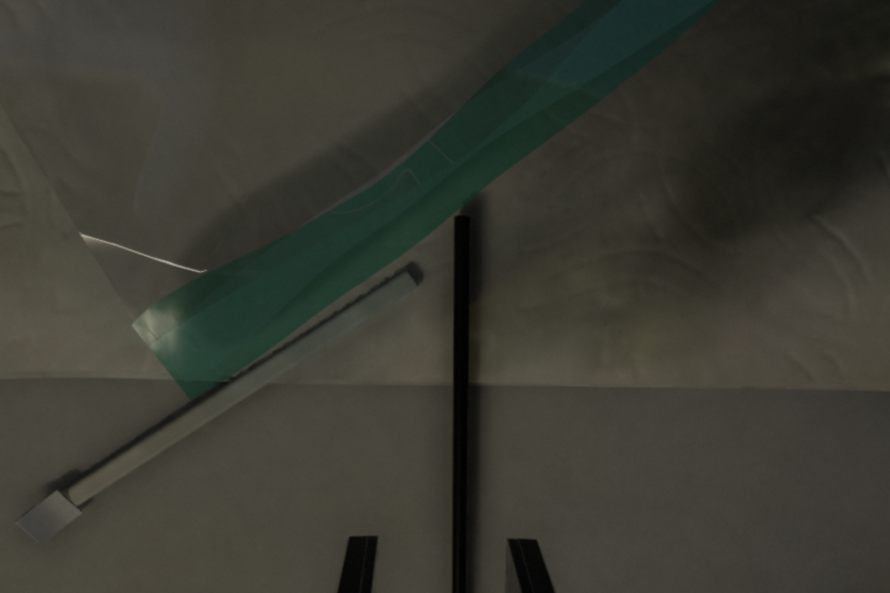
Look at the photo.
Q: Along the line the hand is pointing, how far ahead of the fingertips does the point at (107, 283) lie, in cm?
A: Roughly 4.2 centimeters
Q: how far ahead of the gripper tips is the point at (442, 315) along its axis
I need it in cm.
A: Roughly 4.1 centimeters
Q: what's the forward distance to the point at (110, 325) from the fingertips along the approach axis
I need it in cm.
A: Roughly 4.2 centimeters
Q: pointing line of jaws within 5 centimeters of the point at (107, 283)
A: Nope
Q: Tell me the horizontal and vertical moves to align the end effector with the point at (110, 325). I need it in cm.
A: 7.5 centimeters left / 4.4 centimeters up
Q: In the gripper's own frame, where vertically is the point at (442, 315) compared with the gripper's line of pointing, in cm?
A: 4.7 centimeters up
